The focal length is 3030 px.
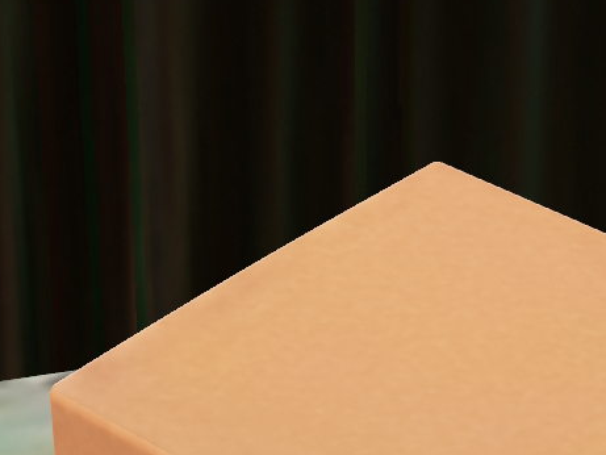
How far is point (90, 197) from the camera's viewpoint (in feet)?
3.101

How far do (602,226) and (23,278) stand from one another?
0.613 feet

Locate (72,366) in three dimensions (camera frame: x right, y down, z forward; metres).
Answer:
(-0.074, 0.045, 0.978)

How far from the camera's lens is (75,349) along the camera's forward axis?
3.199ft

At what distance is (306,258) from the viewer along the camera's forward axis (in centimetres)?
36.9

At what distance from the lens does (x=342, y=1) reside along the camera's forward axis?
895 millimetres

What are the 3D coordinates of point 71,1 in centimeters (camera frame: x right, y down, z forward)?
(-6.9, -6.8, 91.0)

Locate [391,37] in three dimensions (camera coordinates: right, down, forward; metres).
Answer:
(0.026, -0.056, 0.899)

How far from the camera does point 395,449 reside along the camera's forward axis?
335mm

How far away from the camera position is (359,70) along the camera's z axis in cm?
90.5

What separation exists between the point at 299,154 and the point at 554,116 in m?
0.080

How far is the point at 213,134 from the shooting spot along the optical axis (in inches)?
36.39

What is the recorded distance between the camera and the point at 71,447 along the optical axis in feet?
1.143

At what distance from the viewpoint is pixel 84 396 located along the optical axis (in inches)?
13.58
